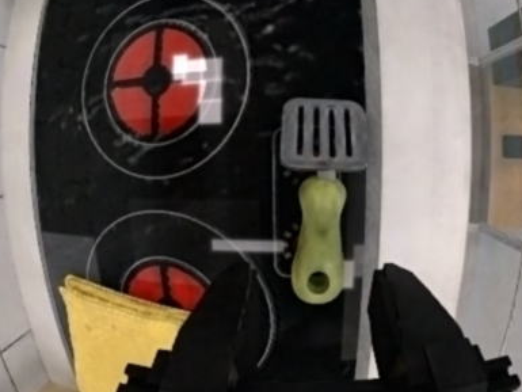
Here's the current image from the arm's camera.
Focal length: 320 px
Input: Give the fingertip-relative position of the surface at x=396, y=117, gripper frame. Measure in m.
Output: Your fingertips get to the surface at x=396, y=117 if you move the hand 0.038 m to the right, 0.041 m up and 0.061 m forward.
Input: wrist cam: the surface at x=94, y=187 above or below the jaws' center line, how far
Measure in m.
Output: Looking through the wrist camera, the vertical separation between the gripper's forward line and the surface at x=94, y=187 is 0.011 m up.
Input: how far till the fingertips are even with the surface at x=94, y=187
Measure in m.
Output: To be level with the surface at x=94, y=187, the gripper must still advance 0.046 m.
